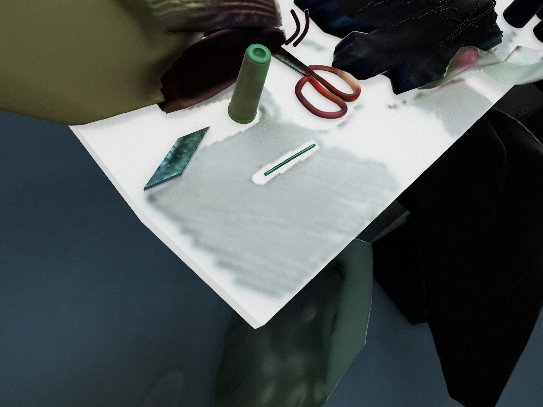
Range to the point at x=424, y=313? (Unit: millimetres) Its depth is about 1205mm.
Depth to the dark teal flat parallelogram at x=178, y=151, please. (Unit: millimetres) Roughly 493mm from the viewpoint.
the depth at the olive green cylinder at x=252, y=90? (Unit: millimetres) Roughly 488mm from the viewpoint.
